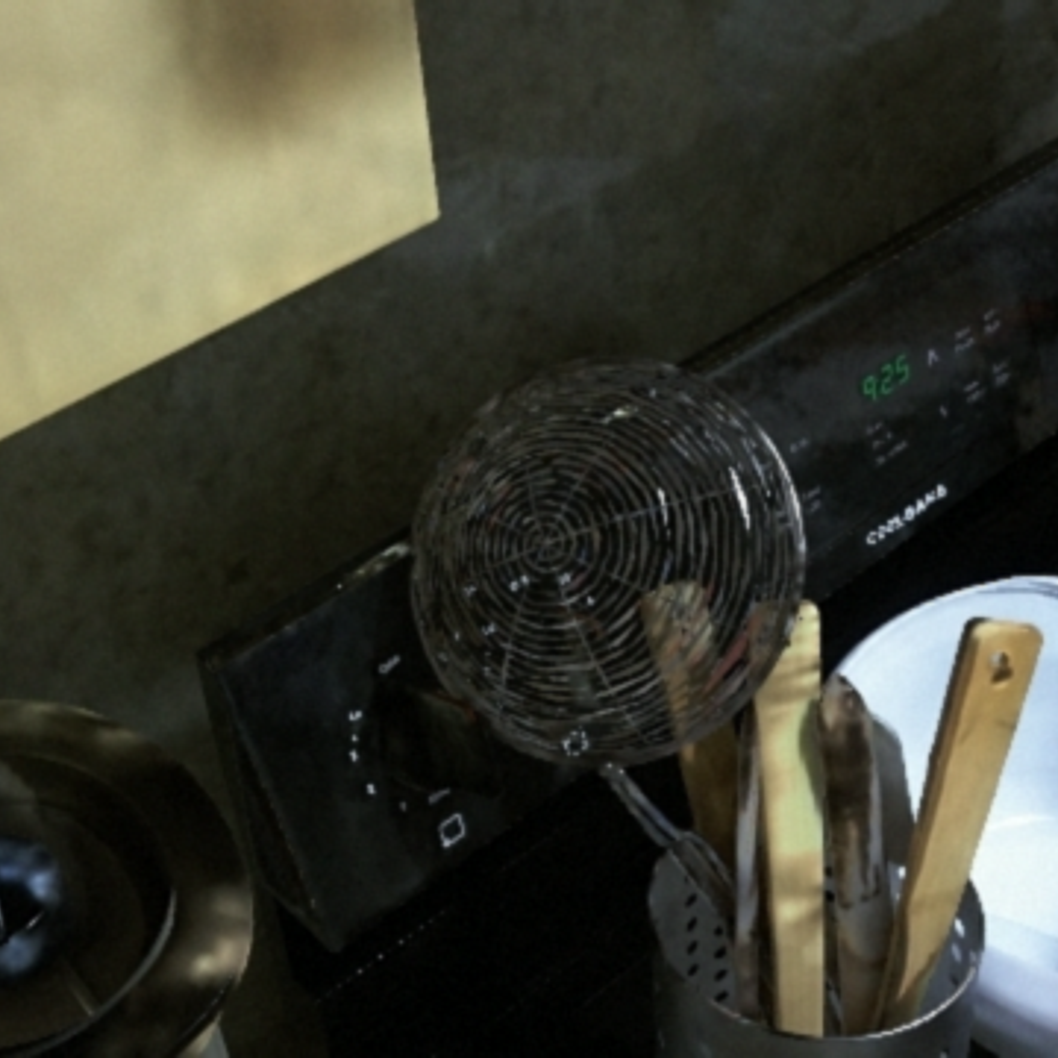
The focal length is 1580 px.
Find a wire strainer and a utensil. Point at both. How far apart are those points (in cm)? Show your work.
Wire strainer: at (504, 730), depth: about 62.1 cm
Utensil: at (747, 930), depth: about 61.5 cm
Offset across the image: about 12.2 cm
Depth offset = 62.1 - 61.5 = 0.6 cm
Total distance = sqrt(offset across the image^2 + depth offset^2) = sqrt(12.2^2 + 0.6^2) = 12.2 cm
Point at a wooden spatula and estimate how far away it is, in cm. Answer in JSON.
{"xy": [980, 703], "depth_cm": 56.3}
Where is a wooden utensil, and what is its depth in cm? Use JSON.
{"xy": [789, 777], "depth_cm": 59.8}
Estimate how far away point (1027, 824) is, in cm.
84.9
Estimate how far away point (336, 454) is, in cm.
73.5
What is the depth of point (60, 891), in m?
0.53
